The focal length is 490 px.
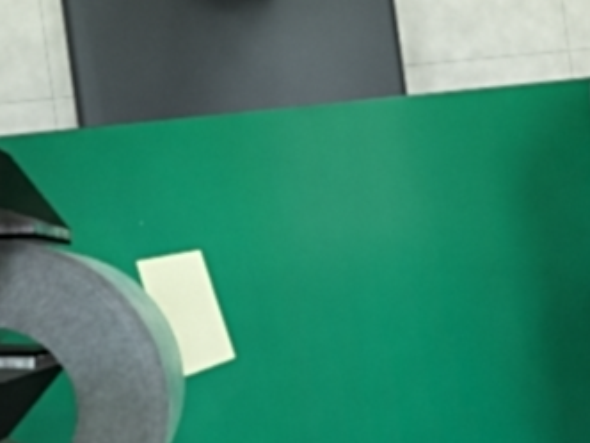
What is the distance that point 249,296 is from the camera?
9.90 inches

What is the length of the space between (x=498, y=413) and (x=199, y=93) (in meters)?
0.731

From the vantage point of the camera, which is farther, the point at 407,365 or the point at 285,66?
the point at 285,66

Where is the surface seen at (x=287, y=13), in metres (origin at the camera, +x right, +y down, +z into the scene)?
(-0.015, -0.349, 0.899)

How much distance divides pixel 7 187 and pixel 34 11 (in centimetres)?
119.1

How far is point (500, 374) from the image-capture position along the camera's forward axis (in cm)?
26.2

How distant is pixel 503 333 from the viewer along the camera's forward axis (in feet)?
0.871

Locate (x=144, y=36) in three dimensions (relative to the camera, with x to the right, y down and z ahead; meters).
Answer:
(-0.251, -0.302, 0.862)

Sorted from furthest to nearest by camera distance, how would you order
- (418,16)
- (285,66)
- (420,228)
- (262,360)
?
(418,16)
(285,66)
(420,228)
(262,360)

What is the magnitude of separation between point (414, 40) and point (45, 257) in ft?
3.964

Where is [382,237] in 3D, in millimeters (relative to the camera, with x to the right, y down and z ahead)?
(47, 10, 265)

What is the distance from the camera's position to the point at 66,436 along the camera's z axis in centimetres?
23.0

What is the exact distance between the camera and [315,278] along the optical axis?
0.843ft

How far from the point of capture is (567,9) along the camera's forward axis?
50.25 inches

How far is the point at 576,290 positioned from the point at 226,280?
193mm

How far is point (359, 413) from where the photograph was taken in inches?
9.83

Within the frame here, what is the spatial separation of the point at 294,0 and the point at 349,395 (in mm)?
802

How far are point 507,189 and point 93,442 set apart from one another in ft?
0.787

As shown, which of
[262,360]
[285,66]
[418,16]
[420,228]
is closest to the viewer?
[262,360]

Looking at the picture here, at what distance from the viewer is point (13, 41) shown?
110.0 cm

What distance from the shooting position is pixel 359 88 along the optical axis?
0.896 m

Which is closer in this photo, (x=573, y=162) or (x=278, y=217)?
(x=278, y=217)

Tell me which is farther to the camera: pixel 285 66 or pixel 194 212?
pixel 285 66
